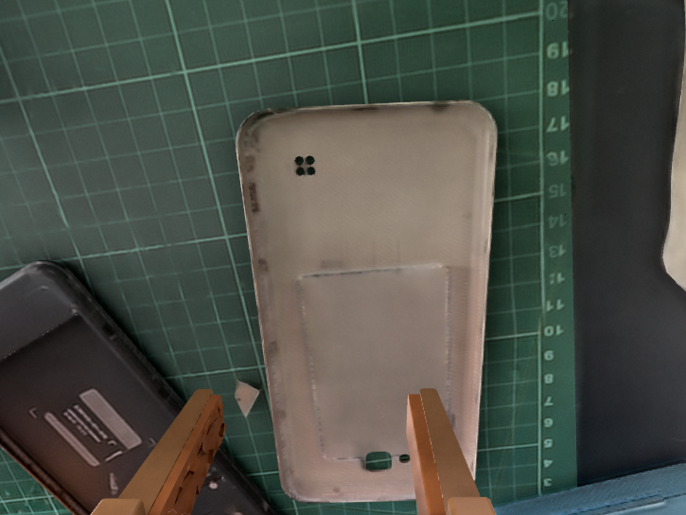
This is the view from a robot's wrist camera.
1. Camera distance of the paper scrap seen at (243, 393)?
156mm
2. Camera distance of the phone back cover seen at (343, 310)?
144mm
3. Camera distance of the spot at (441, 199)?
130mm
